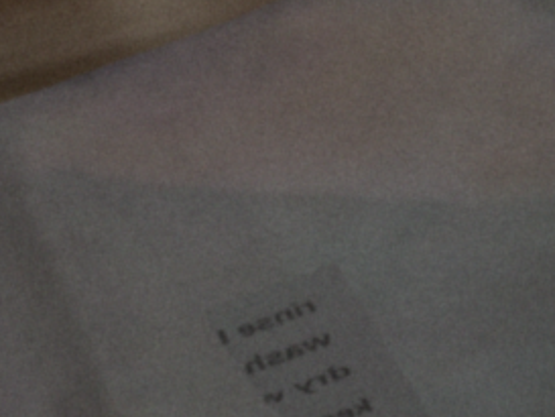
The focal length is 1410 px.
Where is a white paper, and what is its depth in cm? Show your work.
Pixel: (346, 395)
Edge pixels: (278, 416), (388, 349)
Size in pixels = √((388 - 278)² + (416 - 349)²) = 129 px
Real size ≈ 1.8 cm
Distance = focal length · real size / size in pixels = 1410 · 1.8 / 129 = 19.7 cm
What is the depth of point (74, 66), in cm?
28.0
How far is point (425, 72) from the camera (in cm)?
24.4
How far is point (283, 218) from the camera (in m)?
0.222
